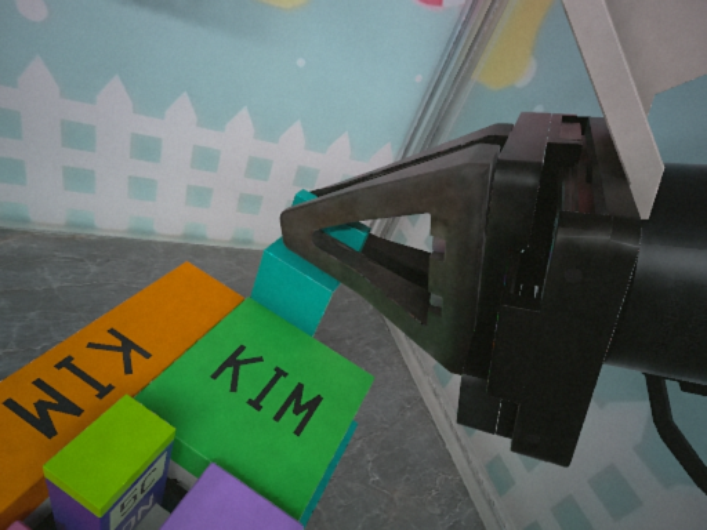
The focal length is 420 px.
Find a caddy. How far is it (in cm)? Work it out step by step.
Location: (297, 294)
Edge pixels: (259, 263), (327, 306)
Apparent size = √((327 - 259)² + (306 - 263)²) = 80 px
True size ≈ 3.0 cm
Depth = focal length · true size / apparent size = 420 · 3.0 / 80 = 15.8 cm
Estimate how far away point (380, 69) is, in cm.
47.0
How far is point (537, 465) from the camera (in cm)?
36.9
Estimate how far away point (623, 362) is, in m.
0.111
